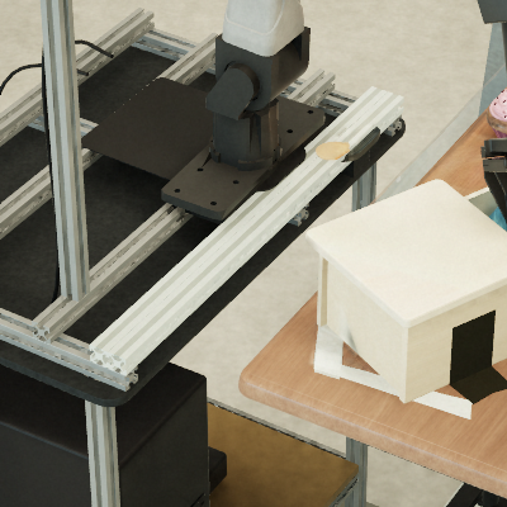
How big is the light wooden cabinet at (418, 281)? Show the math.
Actual span ≈ 18.7 cm
Edge pixels: (345, 215), (503, 359)
Apparent span = √((503 - 345)² + (359 - 215)²) = 214 px
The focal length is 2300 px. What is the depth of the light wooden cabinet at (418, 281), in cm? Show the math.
Depth = focal length · actual span / apparent span = 2300 · 18.7 / 214 = 201.0 cm
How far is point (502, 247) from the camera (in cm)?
197.5
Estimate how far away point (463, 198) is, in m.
2.031
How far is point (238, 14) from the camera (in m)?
2.091
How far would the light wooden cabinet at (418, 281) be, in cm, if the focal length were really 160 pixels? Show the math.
Depth = focal length · actual span / apparent span = 160 · 18.7 / 214 = 14.0 cm
